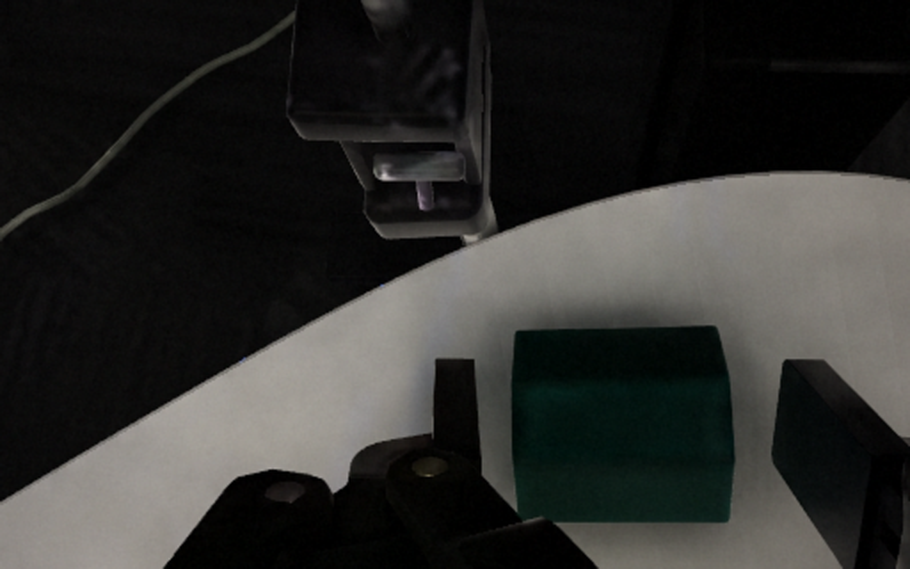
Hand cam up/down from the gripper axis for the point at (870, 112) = up
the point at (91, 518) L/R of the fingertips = left
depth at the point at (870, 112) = 35.7 centimetres
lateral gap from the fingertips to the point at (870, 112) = right by 13.5 centimetres
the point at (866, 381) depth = 19.5 centimetres
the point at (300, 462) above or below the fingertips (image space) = below
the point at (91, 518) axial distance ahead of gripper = 3.0 centimetres
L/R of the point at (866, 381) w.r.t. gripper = right
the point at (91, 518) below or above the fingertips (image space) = below
